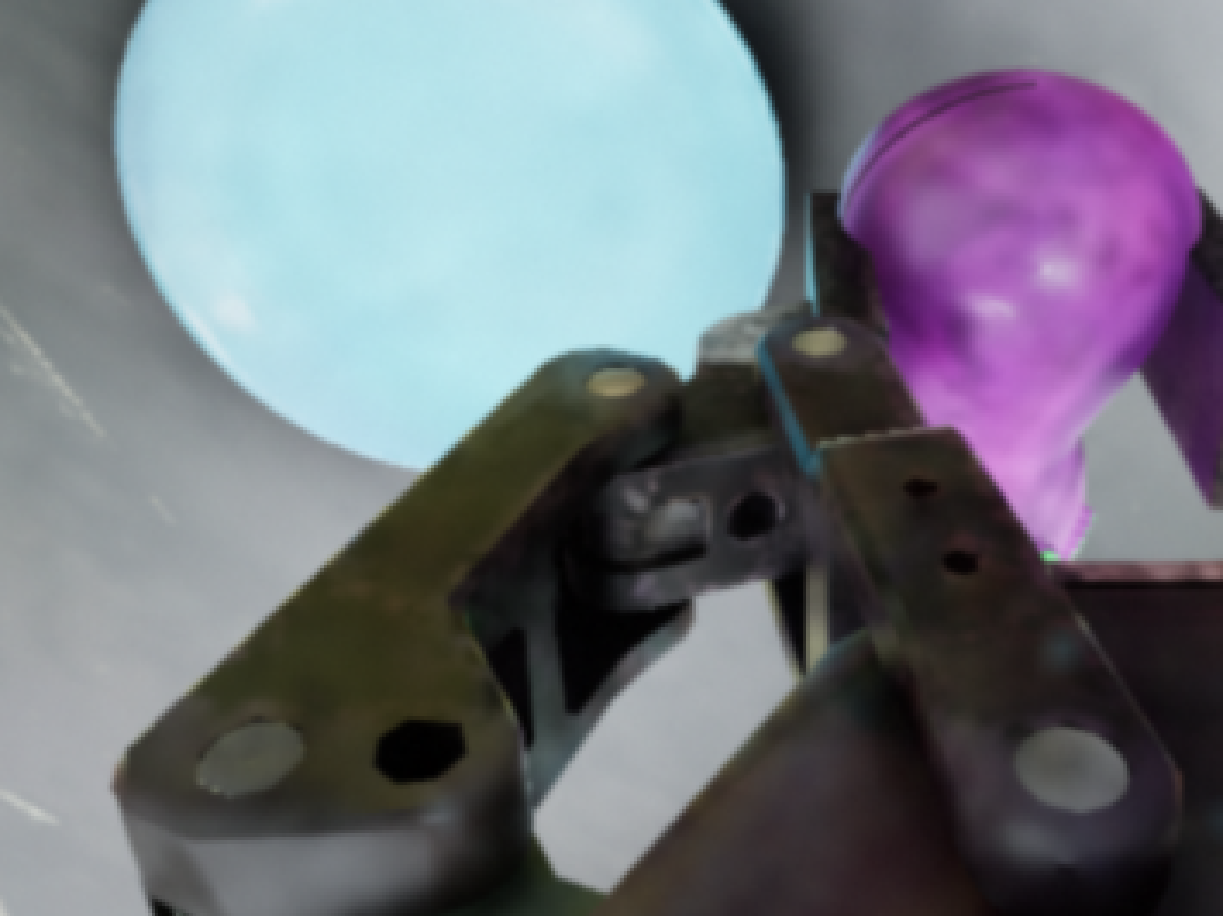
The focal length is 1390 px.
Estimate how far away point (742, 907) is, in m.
0.075
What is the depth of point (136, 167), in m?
0.207
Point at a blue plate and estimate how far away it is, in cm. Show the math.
Position in the image: (366, 263)
Endpoints: (139, 247), (743, 38)
Apparent span = √((743 - 139)² + (247 - 38)²) = 639 px
Actual span ≈ 9.8 cm
Distance = focal length · actual span / apparent span = 1390 · 9.8 / 639 = 21.3 cm
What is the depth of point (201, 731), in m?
0.085
